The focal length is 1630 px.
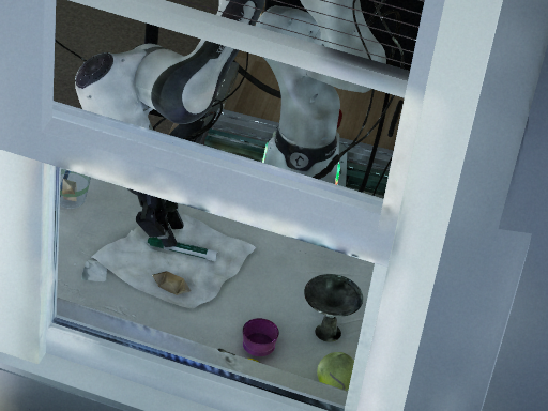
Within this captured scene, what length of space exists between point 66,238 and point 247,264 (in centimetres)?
31.0

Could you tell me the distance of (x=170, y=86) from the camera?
2500 mm

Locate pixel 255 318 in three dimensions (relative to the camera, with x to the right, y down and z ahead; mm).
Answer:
(-31, 185, 2667)

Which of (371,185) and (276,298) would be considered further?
(371,185)

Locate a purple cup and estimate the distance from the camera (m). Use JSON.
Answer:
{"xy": [264, 341], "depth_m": 2.622}

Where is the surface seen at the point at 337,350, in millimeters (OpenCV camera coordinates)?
(103, 235, 2633)

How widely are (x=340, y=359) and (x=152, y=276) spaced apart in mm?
374

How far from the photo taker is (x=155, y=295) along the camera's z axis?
105.27 inches

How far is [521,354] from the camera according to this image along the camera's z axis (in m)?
2.083

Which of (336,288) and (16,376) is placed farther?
(336,288)

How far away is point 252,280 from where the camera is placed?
2.732 metres

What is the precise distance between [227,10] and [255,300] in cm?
49.0

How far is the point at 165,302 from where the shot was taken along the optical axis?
2673 millimetres

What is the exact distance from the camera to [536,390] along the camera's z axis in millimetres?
2113

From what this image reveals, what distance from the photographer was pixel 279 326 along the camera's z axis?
2658mm

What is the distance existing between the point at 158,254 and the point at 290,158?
463 mm

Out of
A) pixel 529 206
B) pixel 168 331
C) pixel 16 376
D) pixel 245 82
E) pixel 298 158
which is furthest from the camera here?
pixel 245 82

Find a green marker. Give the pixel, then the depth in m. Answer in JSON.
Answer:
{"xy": [189, 250], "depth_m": 2.747}

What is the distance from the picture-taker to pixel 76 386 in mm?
2415
